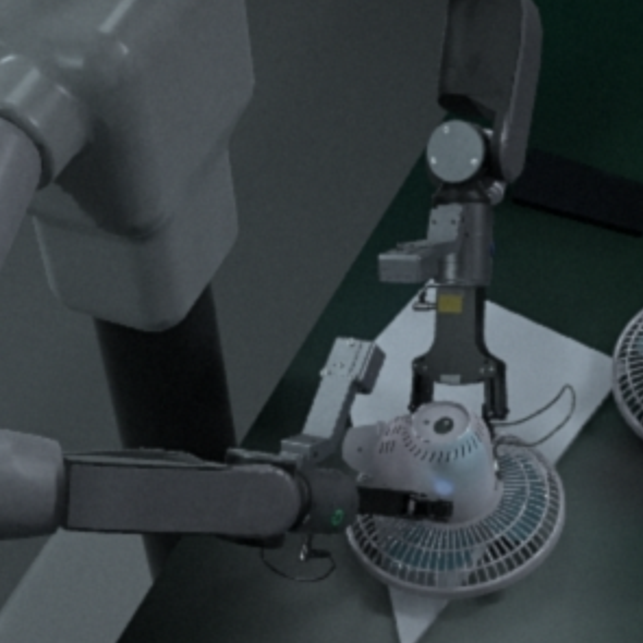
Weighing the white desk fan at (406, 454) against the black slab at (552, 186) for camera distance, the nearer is the white desk fan.
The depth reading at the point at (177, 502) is 1.45 m.
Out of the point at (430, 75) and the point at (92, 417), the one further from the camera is the point at (430, 75).
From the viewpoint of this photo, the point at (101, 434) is 2.97 m away.
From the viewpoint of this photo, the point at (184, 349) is 1.92 m away.
